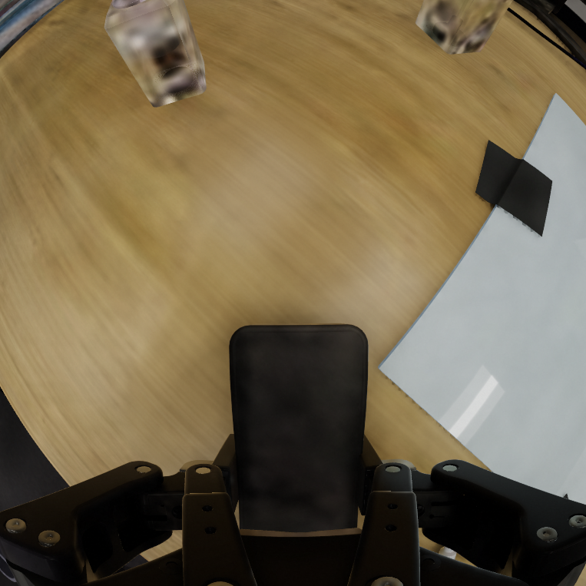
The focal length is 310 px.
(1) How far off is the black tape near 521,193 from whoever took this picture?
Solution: 149mm
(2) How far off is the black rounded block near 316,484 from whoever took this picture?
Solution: 102mm
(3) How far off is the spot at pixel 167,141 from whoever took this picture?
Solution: 159mm
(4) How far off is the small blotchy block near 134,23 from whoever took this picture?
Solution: 92mm
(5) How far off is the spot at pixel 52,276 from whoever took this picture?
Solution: 151mm
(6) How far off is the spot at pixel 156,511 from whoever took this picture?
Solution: 72mm
